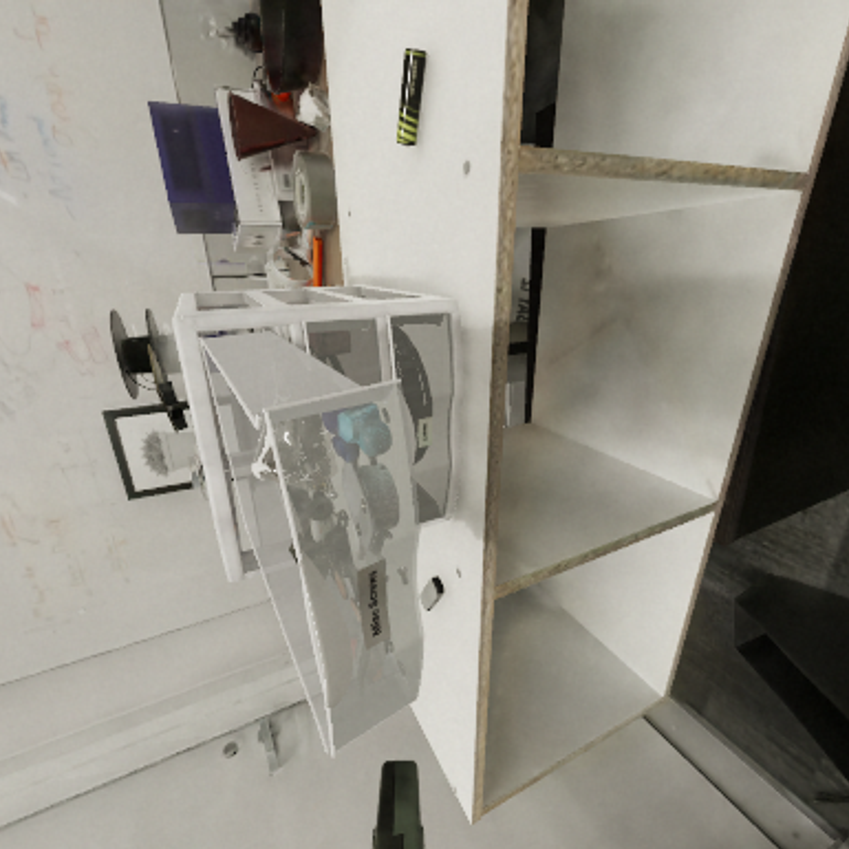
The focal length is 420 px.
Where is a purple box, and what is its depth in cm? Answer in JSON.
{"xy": [177, 133], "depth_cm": 70.6}
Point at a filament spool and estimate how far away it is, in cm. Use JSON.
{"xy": [126, 360], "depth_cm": 92.6}
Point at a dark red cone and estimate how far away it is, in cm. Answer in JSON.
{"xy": [256, 126], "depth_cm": 66.1}
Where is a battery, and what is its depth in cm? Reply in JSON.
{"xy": [404, 129], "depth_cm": 28.8}
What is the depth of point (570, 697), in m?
0.567
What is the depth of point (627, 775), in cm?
108.7
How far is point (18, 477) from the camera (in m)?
1.110
